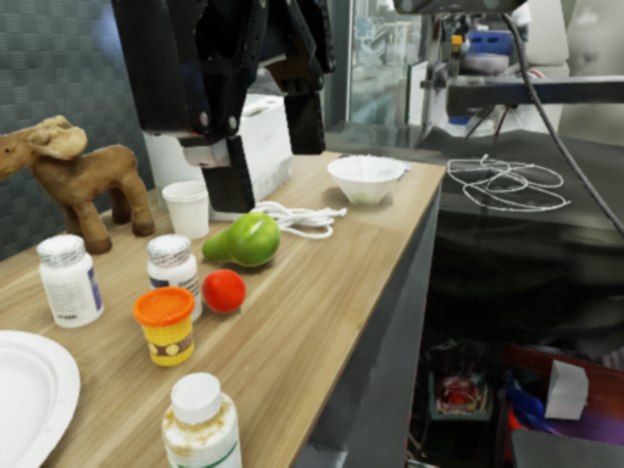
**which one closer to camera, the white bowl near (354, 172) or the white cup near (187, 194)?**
The white cup.

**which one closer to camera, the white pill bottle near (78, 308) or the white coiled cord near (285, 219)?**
The white pill bottle.

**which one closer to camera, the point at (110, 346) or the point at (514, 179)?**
The point at (110, 346).

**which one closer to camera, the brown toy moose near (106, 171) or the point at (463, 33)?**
The point at (463, 33).

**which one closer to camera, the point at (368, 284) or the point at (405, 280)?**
The point at (368, 284).

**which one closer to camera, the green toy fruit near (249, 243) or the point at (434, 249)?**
The green toy fruit near (249, 243).

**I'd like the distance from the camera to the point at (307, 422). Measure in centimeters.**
34.3 cm.

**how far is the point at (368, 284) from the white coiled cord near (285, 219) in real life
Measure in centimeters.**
17.7 cm.

